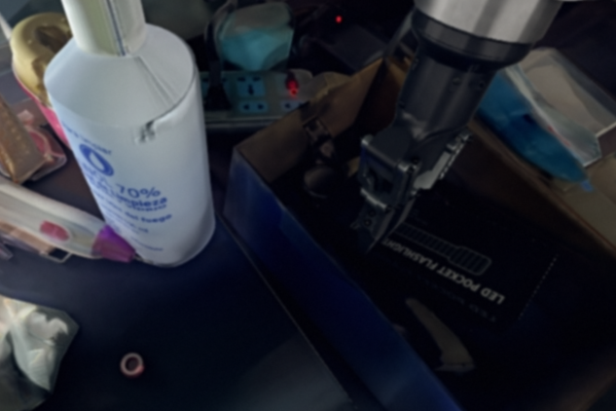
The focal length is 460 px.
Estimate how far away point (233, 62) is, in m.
0.57
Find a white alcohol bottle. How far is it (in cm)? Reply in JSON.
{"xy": [141, 97], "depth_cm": 20.0}
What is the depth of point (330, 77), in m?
0.43
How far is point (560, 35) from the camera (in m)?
0.70
